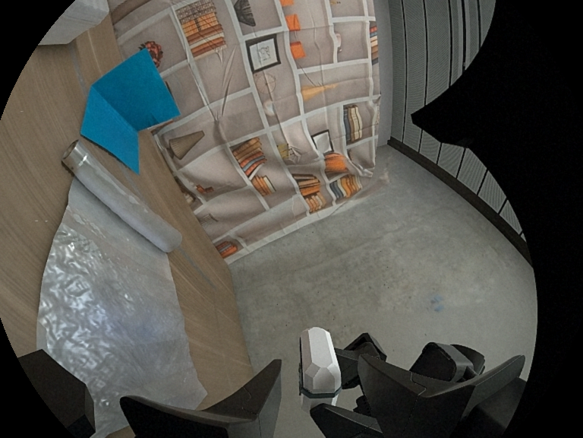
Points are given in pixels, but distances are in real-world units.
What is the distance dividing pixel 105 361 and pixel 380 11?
80.76 inches

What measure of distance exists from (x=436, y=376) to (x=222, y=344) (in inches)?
24.01

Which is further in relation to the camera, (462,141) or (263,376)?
(263,376)

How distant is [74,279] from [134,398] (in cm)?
25.7

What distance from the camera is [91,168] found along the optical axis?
20.7 cm

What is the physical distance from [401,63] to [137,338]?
1962 millimetres

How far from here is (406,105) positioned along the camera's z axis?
134.8cm

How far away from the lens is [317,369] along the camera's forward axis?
93mm

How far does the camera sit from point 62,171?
16.9cm

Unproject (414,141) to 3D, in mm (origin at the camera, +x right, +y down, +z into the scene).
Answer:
(1004, -627, 1445)

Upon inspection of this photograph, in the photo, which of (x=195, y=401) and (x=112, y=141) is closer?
(x=195, y=401)

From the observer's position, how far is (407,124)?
144.2 centimetres

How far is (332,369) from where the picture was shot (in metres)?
0.093

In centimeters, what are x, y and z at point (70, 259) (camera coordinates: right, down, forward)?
(-26.5, 4.9, 15.1)

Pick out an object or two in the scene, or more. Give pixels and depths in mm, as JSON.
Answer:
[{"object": "blue folded sheet", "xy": [116, 121], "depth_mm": 332}]

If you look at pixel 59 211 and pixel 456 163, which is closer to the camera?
pixel 59 211

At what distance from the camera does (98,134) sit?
0.259 metres

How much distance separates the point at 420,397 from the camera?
0.133 ft
